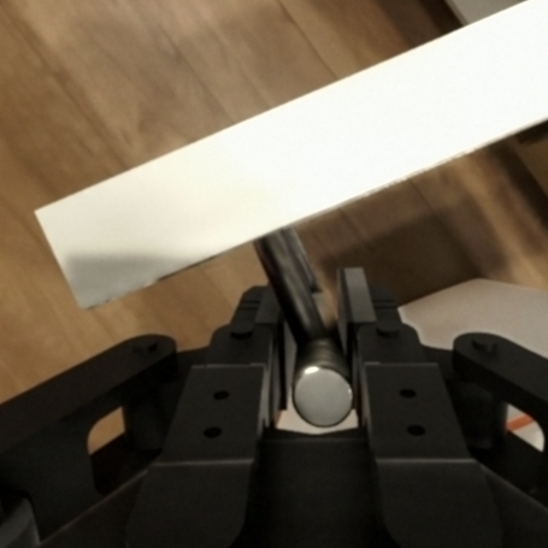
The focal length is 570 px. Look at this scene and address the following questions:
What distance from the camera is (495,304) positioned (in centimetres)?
55.8

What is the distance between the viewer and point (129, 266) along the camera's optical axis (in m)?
0.082

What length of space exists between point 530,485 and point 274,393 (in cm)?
5.2

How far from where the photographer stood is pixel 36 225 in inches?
31.78

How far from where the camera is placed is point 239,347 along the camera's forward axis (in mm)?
112

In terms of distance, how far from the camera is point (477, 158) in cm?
75.5

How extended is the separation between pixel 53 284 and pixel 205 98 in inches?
13.03

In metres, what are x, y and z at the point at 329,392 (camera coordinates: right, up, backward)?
(0.010, -0.021, -0.100)

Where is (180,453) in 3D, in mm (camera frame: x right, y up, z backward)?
(-12, -23, -75)

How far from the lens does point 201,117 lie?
0.776 m

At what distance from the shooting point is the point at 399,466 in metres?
0.066

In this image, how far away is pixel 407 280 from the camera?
0.779 meters

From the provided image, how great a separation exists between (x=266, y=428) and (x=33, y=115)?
2.653 ft

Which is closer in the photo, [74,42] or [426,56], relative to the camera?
[426,56]

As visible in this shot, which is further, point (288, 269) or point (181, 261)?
point (288, 269)

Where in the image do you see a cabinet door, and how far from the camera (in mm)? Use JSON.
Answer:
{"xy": [534, 53], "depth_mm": 75}

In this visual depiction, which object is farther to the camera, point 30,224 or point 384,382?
point 30,224

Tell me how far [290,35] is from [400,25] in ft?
0.486
